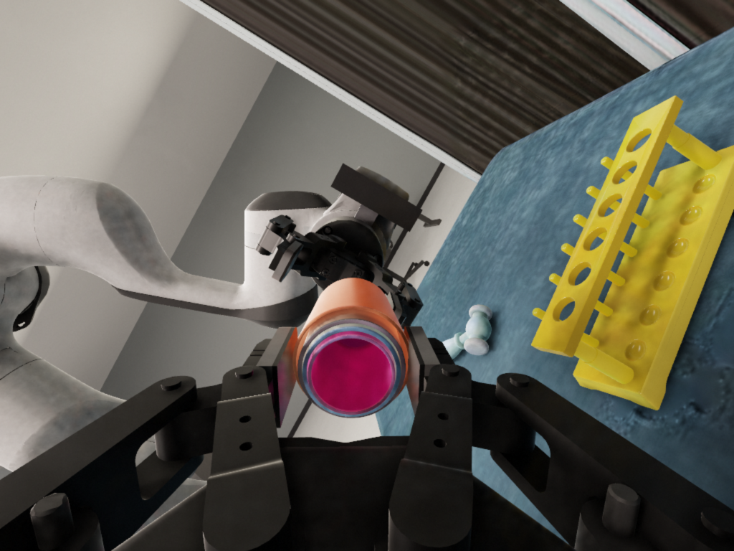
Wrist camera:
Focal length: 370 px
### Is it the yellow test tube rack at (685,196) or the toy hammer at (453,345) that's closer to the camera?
The yellow test tube rack

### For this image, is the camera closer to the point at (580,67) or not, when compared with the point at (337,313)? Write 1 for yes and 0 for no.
0

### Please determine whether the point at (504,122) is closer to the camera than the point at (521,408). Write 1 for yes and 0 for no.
0

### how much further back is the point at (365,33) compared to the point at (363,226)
61.4 cm

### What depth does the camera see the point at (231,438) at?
7.3 cm

